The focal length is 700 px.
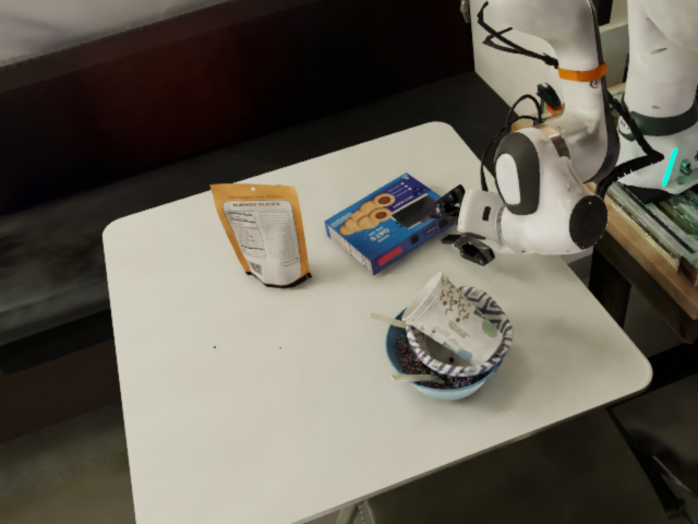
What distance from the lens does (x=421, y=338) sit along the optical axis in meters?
1.030

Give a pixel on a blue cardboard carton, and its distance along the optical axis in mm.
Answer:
[385, 215], 1272 mm

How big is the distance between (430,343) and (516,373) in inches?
5.44

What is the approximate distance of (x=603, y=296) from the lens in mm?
1508

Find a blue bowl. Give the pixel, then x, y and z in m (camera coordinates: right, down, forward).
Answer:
[434,392], at (0.120, 0.183, 0.982)

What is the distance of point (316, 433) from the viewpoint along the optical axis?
102.0 cm

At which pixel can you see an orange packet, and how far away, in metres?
[262,253], 1.200 metres

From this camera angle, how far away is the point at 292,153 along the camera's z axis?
1.944 m

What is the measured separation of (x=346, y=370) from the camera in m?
1.093

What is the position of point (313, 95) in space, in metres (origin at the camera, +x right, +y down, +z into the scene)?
(-0.102, -0.477, 2.009)

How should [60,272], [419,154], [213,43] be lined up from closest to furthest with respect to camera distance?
[419,154] < [60,272] < [213,43]

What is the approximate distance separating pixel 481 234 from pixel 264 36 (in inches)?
44.27

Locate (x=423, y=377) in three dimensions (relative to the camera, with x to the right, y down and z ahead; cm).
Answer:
(10.7, 16.4, 99.9)

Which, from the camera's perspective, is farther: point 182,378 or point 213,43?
point 213,43

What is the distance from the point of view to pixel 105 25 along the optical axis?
195.9 cm

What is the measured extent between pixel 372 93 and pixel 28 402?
1.265 m

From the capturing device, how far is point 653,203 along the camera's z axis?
4.066 feet

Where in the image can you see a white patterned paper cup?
[456,324]

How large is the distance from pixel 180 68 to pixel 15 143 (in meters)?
0.470

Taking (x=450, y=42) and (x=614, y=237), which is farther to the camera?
(x=450, y=42)

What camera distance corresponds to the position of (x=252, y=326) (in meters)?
1.183
